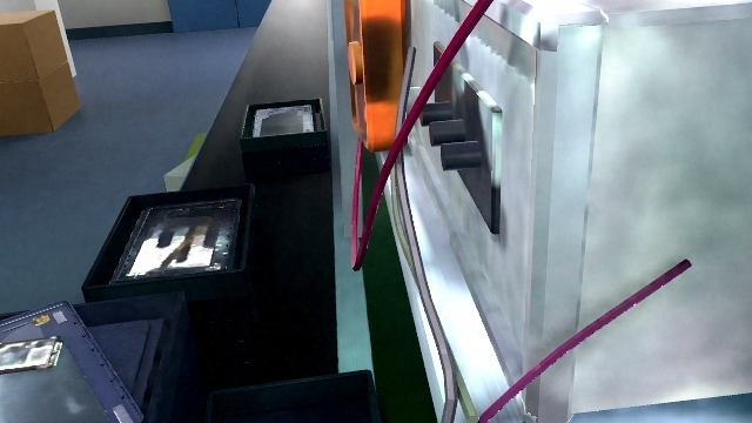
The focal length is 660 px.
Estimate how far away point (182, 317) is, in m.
0.76
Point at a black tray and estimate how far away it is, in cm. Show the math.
Position in the image: (260, 141)
Endpoints: (241, 129), (325, 120)
Size in the image = sqrt((325 - 241)^2 + (129 - 120)^2) = 84 px
Physical size ≈ 22.0 cm
Distance = focal length * physical size / size in the image = 660 * 22.0 / 84 = 172.9 cm
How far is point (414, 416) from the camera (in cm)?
90.5
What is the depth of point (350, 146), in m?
1.29
